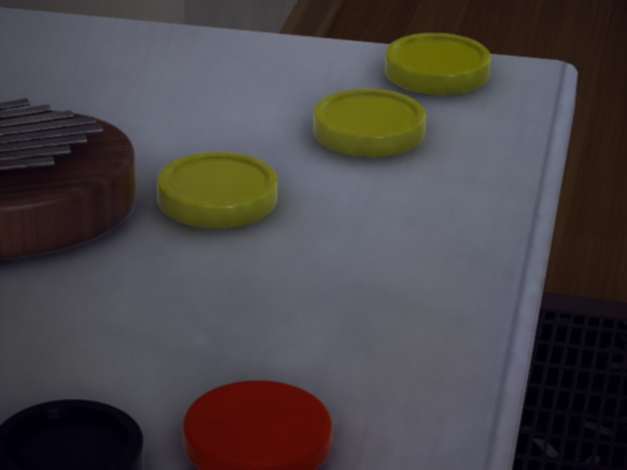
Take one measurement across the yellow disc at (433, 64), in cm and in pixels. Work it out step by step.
Actual size ≈ 3.1 cm
Opposite edges: (385, 64), (489, 64)
Size in pixels = 489 - 385 = 104 px
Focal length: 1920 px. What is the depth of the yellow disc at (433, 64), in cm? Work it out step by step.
Depth = focal length × actual size / size in pixels = 1920 × 3.1 / 104 = 57.2 cm
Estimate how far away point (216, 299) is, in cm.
46.9
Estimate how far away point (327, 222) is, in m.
0.50
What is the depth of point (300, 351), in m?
0.45
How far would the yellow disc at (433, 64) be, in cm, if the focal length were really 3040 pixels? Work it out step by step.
Depth = focal length × actual size / size in pixels = 3040 × 3.1 / 104 = 90.6 cm
